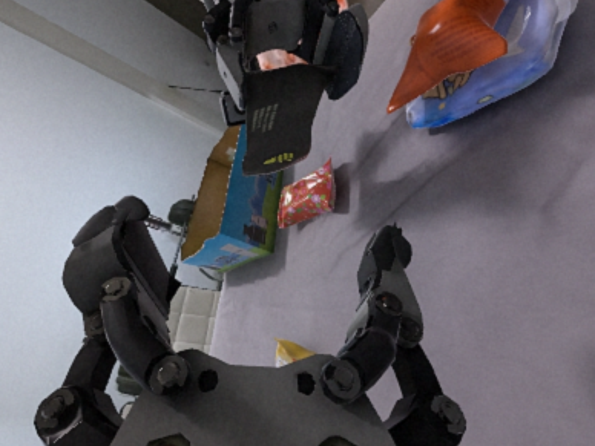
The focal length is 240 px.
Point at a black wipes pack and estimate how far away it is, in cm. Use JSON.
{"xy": [272, 98], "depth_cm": 19.8}
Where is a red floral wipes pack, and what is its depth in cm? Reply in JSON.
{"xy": [304, 203], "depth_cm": 34.4}
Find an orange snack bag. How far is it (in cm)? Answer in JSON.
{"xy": [466, 48], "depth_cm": 16.3}
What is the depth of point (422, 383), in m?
0.08
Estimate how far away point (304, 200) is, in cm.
34.4
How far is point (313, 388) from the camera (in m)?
0.06
